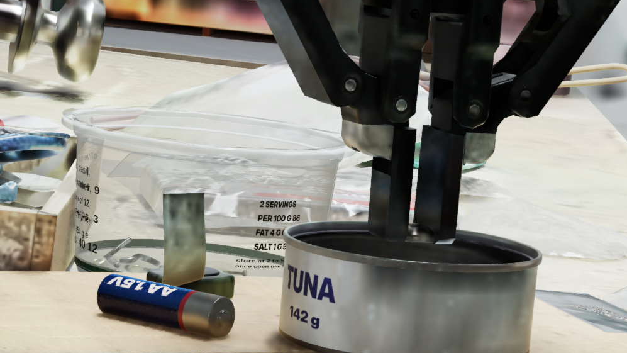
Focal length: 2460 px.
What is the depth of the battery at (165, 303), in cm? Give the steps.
Actual size ≈ 1.4 cm
Edges: (161, 326), (170, 285)
Apparent size = √((170 - 161)² + (326 - 285)²) = 42 px
Depth = focal length × actual size / apparent size = 2460 × 1.4 / 42 = 82.0 cm
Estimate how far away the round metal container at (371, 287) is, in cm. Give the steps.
Actual size ≈ 8.2 cm
Edges: (282, 284), (533, 307)
Apparent size = √((533 - 282)² + (307 - 284)²) = 252 px
Depth = focal length × actual size / apparent size = 2460 × 8.2 / 252 = 80.0 cm
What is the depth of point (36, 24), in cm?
154.9
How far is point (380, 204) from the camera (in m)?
0.807
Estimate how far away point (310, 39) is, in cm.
77.8
